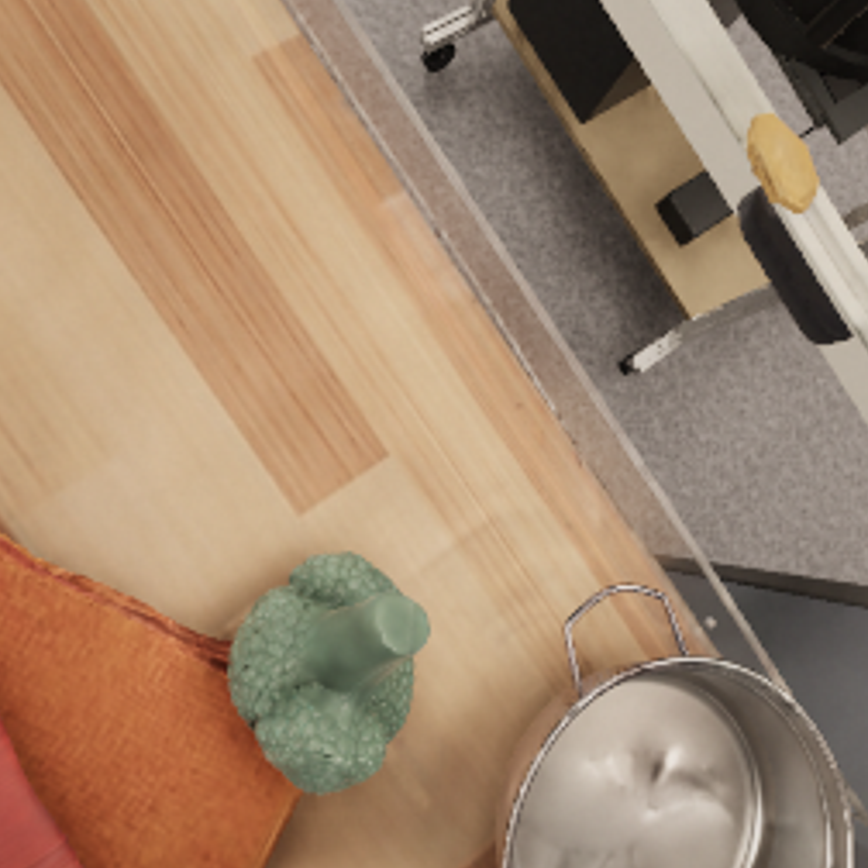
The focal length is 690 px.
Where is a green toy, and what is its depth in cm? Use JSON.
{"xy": [328, 728], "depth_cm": 15.2}
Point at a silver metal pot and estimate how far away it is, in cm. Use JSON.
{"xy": [673, 766], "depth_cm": 21.2}
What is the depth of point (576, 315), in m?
0.873
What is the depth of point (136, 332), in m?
0.186
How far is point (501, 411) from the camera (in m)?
0.209
